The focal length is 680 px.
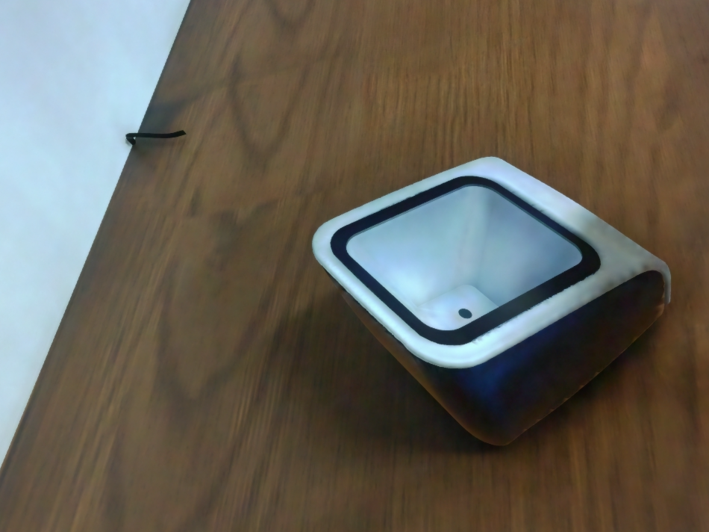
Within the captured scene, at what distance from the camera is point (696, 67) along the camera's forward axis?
372mm

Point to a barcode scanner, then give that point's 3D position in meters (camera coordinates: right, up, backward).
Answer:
[457,289], at (0.043, -0.010, -0.287)

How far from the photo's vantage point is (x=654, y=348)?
28.7cm

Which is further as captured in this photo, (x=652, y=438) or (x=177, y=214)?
(x=177, y=214)

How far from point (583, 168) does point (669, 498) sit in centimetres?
17.1

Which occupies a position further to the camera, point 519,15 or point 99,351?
point 519,15

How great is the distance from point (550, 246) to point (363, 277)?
0.076m

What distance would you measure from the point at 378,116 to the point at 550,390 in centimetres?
22.8

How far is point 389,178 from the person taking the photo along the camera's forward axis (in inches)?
15.43

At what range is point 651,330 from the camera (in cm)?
29.2

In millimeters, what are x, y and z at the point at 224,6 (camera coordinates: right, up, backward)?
(-109, 217, -568)

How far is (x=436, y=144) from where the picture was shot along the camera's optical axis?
39.7cm

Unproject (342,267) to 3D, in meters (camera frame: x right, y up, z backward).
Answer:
(-0.004, 0.000, -0.243)

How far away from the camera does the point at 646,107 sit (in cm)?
36.6

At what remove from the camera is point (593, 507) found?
0.845 feet

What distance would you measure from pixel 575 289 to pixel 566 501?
88 millimetres

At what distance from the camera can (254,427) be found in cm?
32.2

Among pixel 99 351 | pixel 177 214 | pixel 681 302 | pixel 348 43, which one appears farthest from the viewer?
pixel 348 43
